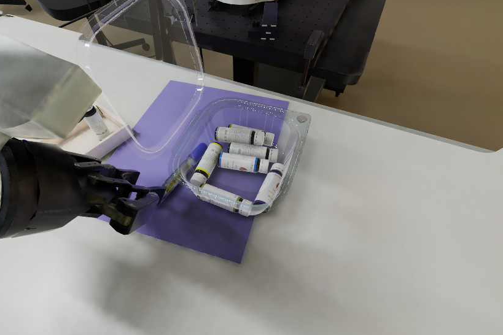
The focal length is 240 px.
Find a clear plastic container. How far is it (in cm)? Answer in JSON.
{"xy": [154, 18], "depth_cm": 26.7}
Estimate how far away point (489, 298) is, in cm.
27.4
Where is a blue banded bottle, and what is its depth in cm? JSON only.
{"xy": [226, 160], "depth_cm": 36.3}
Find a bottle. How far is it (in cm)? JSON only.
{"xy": [222, 136], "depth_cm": 38.2}
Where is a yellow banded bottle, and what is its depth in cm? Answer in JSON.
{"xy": [213, 153], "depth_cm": 37.0}
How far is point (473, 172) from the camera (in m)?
0.368
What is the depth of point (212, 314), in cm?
27.5
